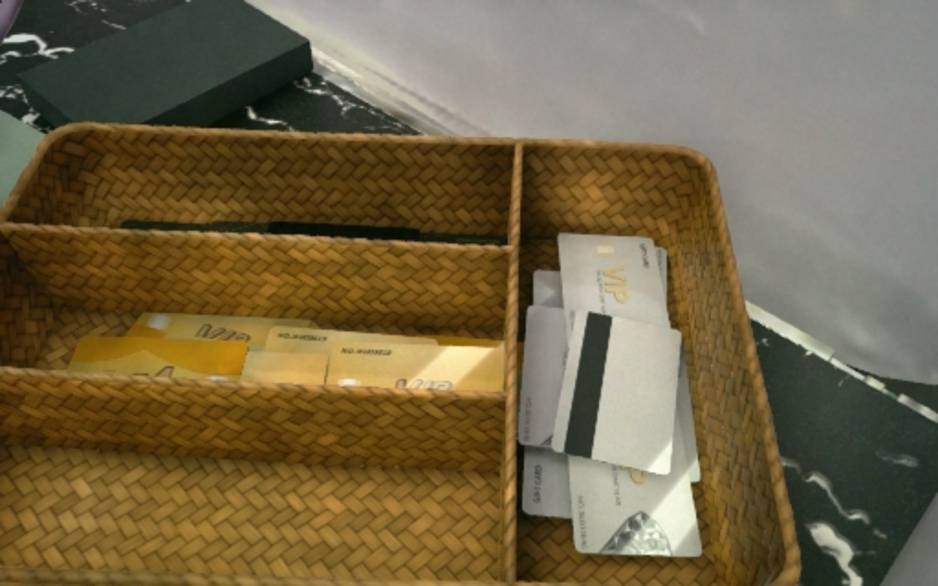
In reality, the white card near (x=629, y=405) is 0.054 metres wide.
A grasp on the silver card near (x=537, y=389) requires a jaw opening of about 0.020 metres.
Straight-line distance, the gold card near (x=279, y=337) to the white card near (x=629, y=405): 0.176 metres.
